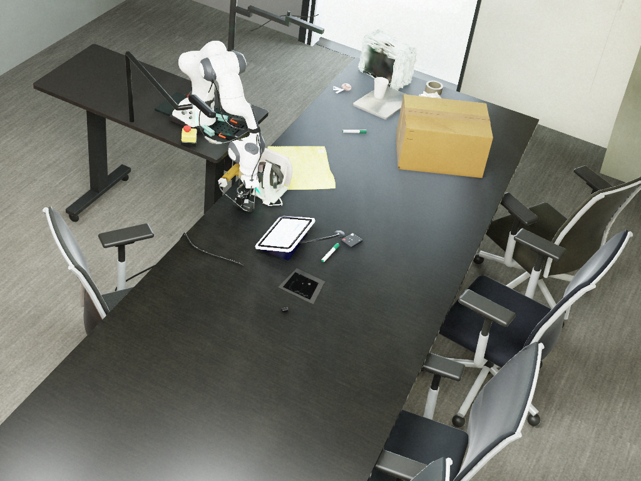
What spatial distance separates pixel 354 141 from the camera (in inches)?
208.91

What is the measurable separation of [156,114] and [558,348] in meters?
2.485

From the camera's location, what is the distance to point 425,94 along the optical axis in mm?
5560

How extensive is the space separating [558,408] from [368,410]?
59.87 inches

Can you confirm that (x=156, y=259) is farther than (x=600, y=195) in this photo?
Yes

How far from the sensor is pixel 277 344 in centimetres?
409.2

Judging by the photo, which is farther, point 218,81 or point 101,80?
point 101,80

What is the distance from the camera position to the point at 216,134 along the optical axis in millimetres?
4985

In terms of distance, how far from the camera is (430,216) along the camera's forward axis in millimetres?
4875

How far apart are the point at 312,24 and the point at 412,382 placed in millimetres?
2070

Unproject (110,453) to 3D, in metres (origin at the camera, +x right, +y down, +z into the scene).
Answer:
(-0.769, 0.780, 3.583)

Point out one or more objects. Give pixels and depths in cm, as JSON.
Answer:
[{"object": "tablet", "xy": [274, 238], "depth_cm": 451.3}, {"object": "flat square slab", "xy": [392, 100], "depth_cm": 563.7}, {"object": "chair", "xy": [97, 302], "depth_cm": 413.2}, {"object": "brown cardboard box", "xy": [442, 150], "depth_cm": 506.6}]

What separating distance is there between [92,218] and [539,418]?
2.756 meters

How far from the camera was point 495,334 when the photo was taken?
4.666 metres

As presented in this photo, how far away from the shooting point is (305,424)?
3.785 m

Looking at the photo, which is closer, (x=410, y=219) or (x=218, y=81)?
(x=218, y=81)

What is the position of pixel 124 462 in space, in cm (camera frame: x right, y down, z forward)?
(-71.1, 80.7, 356.1)

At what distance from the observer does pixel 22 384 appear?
4723 mm
